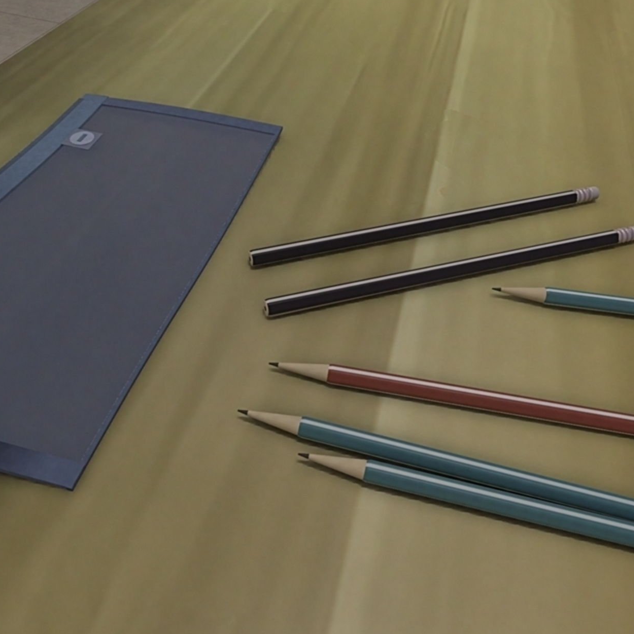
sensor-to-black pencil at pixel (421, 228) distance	0.288m.
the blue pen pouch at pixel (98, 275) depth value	0.254m.
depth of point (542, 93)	0.408m.
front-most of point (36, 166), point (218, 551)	Point (218, 551).
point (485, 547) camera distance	0.187m.
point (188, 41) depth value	0.423m.
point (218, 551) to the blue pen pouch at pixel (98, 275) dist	0.128m.
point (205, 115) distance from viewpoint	0.343m.
